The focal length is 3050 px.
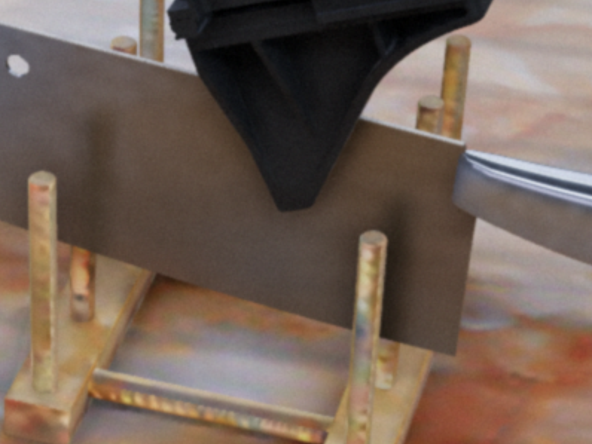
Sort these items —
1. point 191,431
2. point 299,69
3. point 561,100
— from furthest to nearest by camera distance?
point 561,100 > point 191,431 > point 299,69

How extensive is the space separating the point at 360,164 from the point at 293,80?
0.133ft

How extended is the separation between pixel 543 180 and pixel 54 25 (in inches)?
14.73

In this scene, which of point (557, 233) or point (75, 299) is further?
point (75, 299)

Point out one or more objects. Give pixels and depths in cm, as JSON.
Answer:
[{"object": "wooden rack", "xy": [87, 306], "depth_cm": 110.0}]

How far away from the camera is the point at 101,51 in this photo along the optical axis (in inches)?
40.03

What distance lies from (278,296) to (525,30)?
319 millimetres

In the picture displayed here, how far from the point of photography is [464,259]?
1017mm

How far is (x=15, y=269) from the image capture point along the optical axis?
1157 millimetres

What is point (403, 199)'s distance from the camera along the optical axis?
101.2cm

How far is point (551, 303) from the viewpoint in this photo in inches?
45.80

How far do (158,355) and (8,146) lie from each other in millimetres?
113

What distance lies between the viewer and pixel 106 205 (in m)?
1.050

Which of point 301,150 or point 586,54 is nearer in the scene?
point 301,150

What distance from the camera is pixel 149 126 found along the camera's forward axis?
1.027 metres

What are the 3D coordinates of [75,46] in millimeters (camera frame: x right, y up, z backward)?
(-74, 59, -1019)

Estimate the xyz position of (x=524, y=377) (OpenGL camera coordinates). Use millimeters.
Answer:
(84, -57, -1124)

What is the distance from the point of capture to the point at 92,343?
109.3 cm
